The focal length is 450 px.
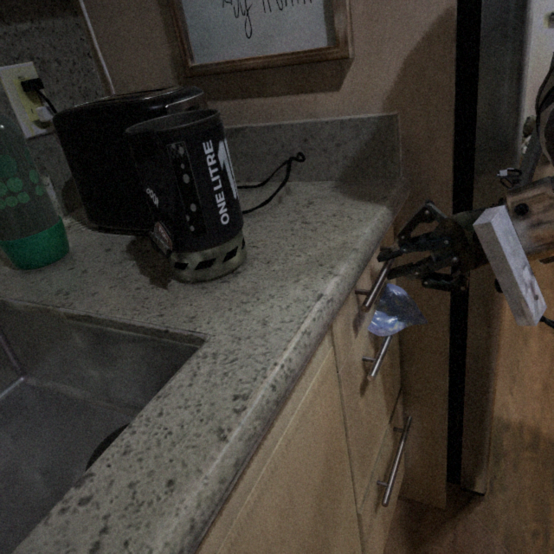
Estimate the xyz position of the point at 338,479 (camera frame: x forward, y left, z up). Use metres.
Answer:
(0.631, -0.088, -0.286)

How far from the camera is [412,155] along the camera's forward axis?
2.311ft

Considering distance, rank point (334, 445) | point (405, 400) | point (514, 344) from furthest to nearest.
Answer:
point (514, 344), point (405, 400), point (334, 445)

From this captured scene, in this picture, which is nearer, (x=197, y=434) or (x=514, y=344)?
(x=197, y=434)

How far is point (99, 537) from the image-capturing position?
10.60 inches

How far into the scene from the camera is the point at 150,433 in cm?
33.5

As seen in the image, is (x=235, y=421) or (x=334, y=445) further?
(x=334, y=445)

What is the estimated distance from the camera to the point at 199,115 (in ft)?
1.703

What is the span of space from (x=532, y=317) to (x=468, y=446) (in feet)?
2.230

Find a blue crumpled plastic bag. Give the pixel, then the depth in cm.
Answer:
(402,311), 73.7 cm

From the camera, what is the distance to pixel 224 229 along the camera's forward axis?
0.500 meters

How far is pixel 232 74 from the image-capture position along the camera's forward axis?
30.26 inches

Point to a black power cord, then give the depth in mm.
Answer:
(298,158), 672 mm

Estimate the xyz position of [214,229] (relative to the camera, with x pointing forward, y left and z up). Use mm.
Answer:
(492, 69, 52)

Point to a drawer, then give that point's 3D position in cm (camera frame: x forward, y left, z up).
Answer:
(364,376), at (69.7, -13.7, -15.5)

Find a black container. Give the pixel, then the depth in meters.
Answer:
(176, 159), 0.448 meters

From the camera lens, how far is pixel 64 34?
0.824m

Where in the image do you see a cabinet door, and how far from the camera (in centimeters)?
[318,486], 56.1 centimeters

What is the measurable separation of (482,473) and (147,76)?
1.147 m

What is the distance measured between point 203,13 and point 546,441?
4.345 feet

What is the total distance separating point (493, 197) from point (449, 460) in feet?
2.248

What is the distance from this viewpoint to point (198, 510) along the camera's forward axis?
28.3 centimetres
